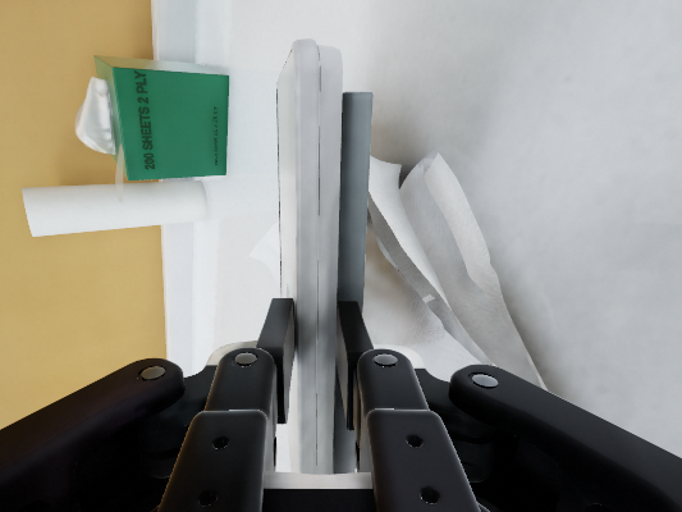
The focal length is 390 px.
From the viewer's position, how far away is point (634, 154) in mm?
140

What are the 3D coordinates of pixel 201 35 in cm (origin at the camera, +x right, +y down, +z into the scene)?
(-17.1, -27.0, 46.9)

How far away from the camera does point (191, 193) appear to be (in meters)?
0.540

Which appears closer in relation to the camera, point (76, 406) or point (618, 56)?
point (76, 406)

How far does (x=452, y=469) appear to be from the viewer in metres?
0.052

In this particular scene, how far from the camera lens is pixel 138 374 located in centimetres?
7.7

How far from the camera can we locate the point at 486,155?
0.185m

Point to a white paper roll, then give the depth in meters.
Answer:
(51, 213), 0.445 meters

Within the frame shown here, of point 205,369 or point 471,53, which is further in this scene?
point 471,53

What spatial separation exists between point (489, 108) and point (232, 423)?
173mm

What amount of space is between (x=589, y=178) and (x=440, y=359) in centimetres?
9.7

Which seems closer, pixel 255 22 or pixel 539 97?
pixel 539 97

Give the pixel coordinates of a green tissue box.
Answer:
(181, 140)

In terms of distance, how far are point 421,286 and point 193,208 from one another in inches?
16.53

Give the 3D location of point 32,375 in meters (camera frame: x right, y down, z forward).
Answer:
(-0.540, 0.209, 0.649)

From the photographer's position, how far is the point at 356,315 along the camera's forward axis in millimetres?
116

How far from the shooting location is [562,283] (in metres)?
0.166

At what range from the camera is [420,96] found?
0.690 ft

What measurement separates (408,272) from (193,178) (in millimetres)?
469
